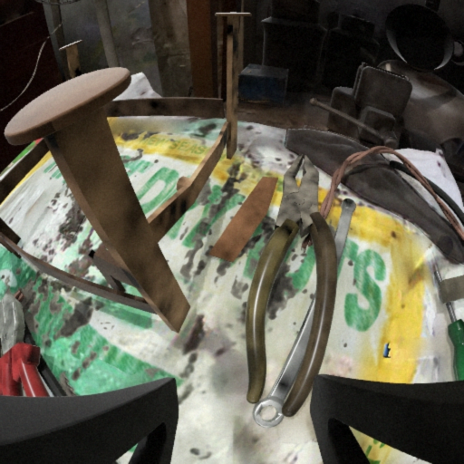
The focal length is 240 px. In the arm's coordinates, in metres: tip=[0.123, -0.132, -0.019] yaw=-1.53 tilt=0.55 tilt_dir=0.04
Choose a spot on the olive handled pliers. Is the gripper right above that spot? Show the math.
Olive handled pliers: at (296, 209)
Spot straight below the gripper: (238, 389)
Gap right in the picture: about 0.047 m
Gap up in the picture: about 0.126 m
Picture right, in the arm's axes = (cos(yaw), sin(yaw)) = (cos(-1.53), sin(-1.53)) = (0.041, -0.999)
Picture up, in the arm's axes = (-sin(yaw), cos(yaw)) = (0.999, 0.041)
Move = gap right * picture right + gap up * picture up = 0.047 * (0.041, -0.999) + 0.126 * (0.999, 0.041) = (0.128, -0.042) m
New position = tip + move = (0.123, -0.132) + (0.128, -0.042) = (0.251, -0.174) m
Distance to move = sqrt(0.128^2 + (-0.042)^2) = 0.135 m
Lined up (within 0.02 m)? 0.135 >= 0.02, so no
